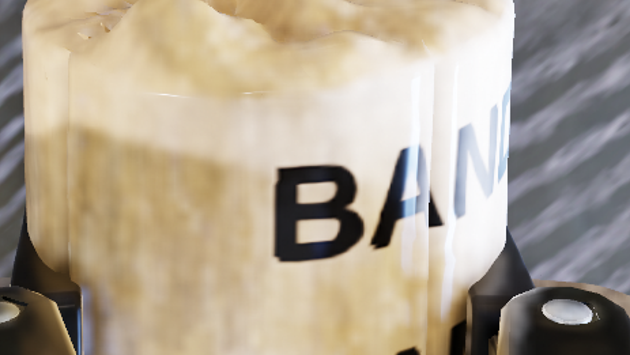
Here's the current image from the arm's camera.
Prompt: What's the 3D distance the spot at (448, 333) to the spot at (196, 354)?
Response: Close to 2.5 cm.

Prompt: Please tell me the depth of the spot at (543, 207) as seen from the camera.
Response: It's 23.3 cm away.

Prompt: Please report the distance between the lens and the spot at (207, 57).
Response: Somewhere near 13.9 cm.

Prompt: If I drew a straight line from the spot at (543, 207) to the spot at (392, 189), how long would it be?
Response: The distance is about 9.2 cm.

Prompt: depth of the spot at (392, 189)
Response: Looks like 14.6 cm.

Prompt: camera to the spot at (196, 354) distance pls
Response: Roughly 14.9 cm.

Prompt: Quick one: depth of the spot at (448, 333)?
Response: It's 15.7 cm away.

